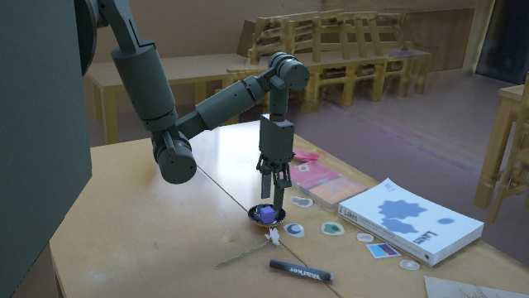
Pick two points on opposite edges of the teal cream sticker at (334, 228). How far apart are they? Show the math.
True size ≈ 5.7 cm
Endpoints: (321, 228), (343, 228)
Size in pixels = 343 − 321 = 22 px
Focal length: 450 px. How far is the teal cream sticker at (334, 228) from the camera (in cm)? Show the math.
Depth = focal length × true size / size in pixels = 450 × 5.7 / 22 = 116.6 cm
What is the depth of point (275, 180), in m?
1.084
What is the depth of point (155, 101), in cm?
81.3
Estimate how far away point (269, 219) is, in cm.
116.4
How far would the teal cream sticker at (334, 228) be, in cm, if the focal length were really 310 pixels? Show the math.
Depth = focal length × true size / size in pixels = 310 × 5.7 / 22 = 80.3 cm
